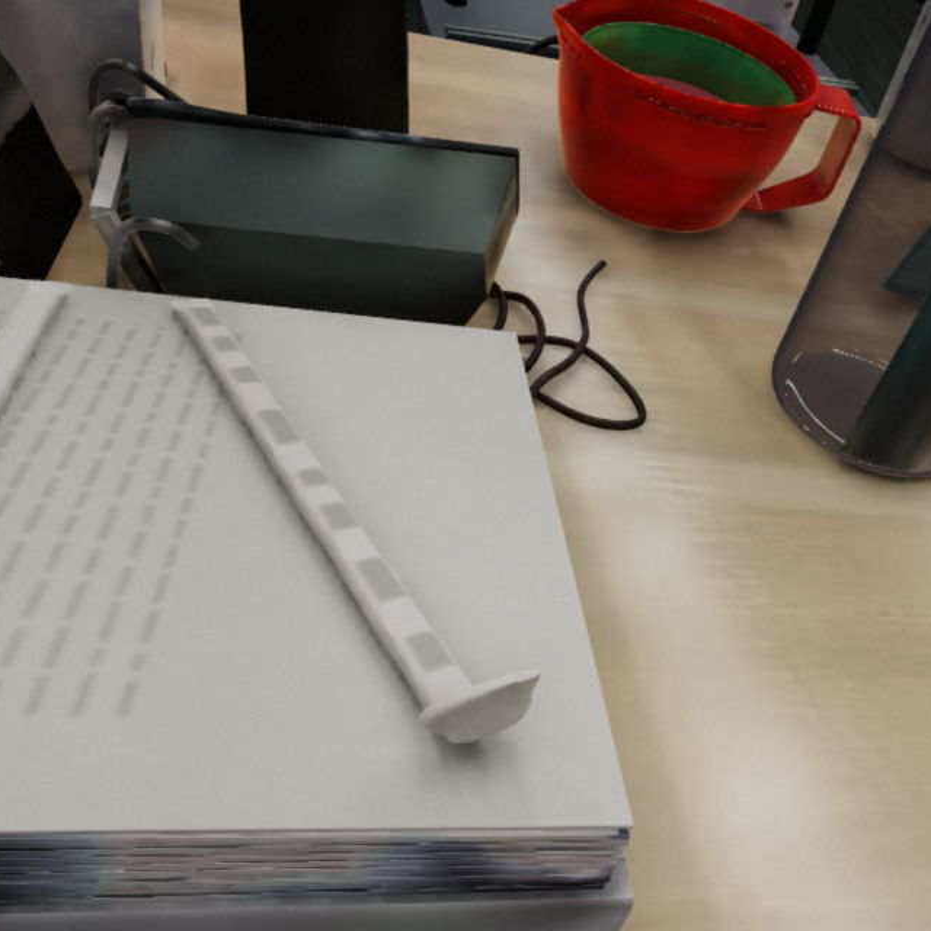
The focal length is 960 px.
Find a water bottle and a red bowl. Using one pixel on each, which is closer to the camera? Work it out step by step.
Water bottle: at (893, 312), depth ≈ 35.4 cm
Red bowl: at (691, 181), depth ≈ 47.9 cm
Depths: 35.4 < 47.9
Closer to the camera: water bottle
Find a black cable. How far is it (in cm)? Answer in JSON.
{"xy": [502, 298], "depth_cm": 42.1}
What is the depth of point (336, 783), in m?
0.178
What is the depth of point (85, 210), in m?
0.413
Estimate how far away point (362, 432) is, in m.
0.281
